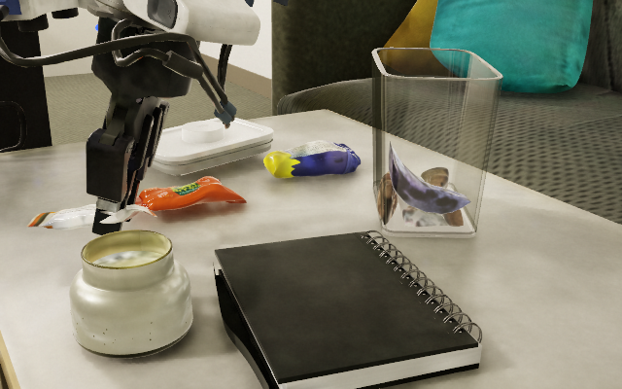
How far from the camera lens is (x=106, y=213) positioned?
54.6 cm

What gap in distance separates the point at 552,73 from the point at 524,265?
29.04 inches

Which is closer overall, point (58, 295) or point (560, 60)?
point (58, 295)

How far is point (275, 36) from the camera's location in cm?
144.6

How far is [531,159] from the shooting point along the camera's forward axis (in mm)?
983

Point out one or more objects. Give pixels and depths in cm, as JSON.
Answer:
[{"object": "white packet", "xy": [63, 217], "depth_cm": 55.6}, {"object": "clear container", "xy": [442, 104], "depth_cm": 57.8}, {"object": "orange packet", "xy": [171, 194], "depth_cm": 66.1}, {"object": "black notebook", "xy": [351, 297], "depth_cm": 48.3}, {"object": "blue packet", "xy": [321, 161], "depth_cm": 77.0}]

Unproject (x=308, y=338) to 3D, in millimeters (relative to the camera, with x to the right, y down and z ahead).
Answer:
(-2, 91, 432)

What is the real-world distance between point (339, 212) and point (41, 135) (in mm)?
541

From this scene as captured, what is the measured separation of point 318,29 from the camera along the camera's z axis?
1.409 metres

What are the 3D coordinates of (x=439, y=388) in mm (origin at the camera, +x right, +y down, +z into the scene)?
(79, 120, 422)

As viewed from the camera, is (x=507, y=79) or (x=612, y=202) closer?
(x=612, y=202)

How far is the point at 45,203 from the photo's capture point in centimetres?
69.7

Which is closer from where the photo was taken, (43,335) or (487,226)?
(43,335)

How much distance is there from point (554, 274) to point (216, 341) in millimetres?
286

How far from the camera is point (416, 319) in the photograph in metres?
0.457

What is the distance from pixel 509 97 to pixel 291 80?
0.455 meters

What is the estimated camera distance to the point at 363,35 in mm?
1473

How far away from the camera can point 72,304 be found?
44.5 cm
